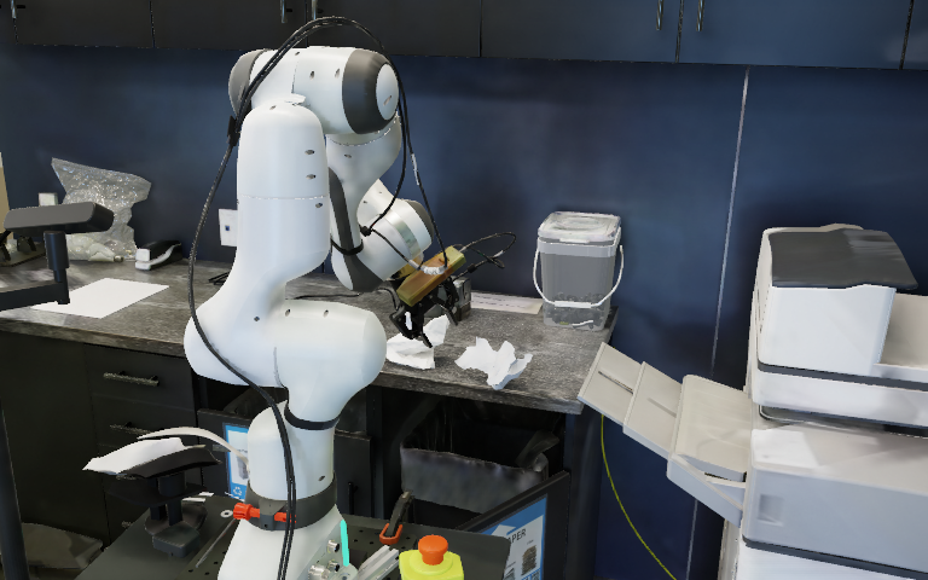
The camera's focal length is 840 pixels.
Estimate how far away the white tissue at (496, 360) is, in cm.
182.0
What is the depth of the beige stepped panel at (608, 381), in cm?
169.7
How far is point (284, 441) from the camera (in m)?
1.026
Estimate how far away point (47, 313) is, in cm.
214.7
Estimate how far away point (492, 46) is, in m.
1.861
